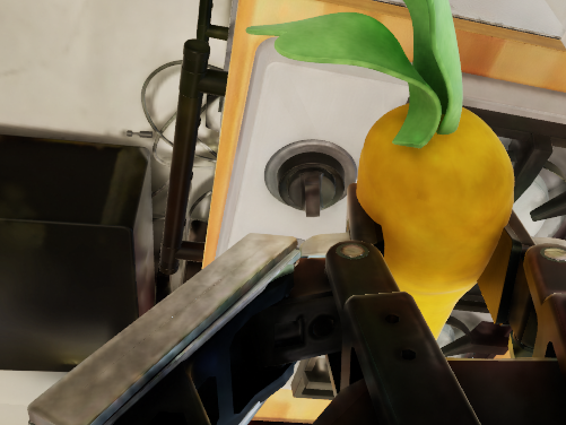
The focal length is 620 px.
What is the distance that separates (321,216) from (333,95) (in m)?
0.083

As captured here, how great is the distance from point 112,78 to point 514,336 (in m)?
0.919

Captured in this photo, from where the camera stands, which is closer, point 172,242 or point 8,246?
point 172,242

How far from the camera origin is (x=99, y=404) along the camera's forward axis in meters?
0.083

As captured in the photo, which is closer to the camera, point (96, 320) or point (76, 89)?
point (76, 89)

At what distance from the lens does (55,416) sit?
8.1 cm

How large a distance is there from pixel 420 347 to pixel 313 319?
3.6 centimetres

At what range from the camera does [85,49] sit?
0.930 m

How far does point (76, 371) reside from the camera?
8.8cm

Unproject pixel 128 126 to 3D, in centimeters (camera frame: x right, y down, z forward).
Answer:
(-25.3, -14.2, 103.0)

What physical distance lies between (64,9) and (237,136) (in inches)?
26.33

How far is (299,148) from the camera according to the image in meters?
0.316

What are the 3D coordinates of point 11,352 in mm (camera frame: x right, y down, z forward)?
(-488, 252, 1150)

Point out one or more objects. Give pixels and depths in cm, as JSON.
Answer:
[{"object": "orange-yellow carrot", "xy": [426, 224], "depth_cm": 13.2}, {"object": "stove knob", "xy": [322, 174], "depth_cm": 31.4}]

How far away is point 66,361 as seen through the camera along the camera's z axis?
46.31 inches

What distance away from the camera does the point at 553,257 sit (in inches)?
4.84

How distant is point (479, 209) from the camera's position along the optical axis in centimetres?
13.0

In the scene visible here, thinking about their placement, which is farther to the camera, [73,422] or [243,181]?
[243,181]
